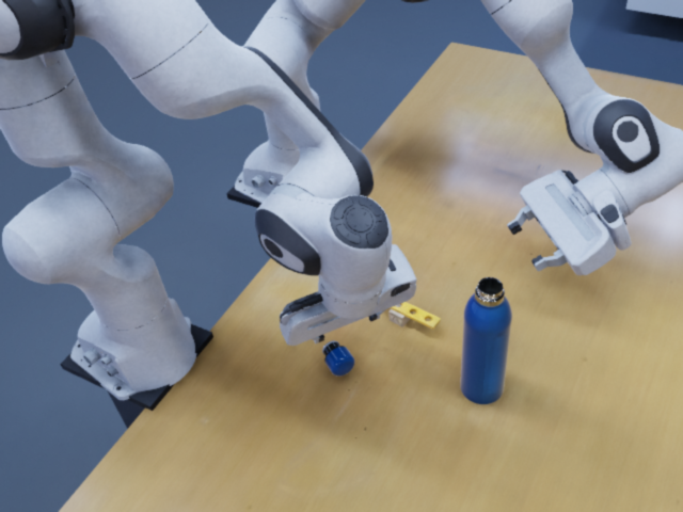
Along the camera's viewing axis, the yellow strip at pixel column 437, row 320 is 121.1 centimetres out.
Relative to the camera, the blue bottle at pixel column 482, row 333 sits at a depth of 100.1 centimetres.
Between the point at column 194, row 102 and the point at column 335, row 148, the one more in the foreground is the point at column 194, row 102.
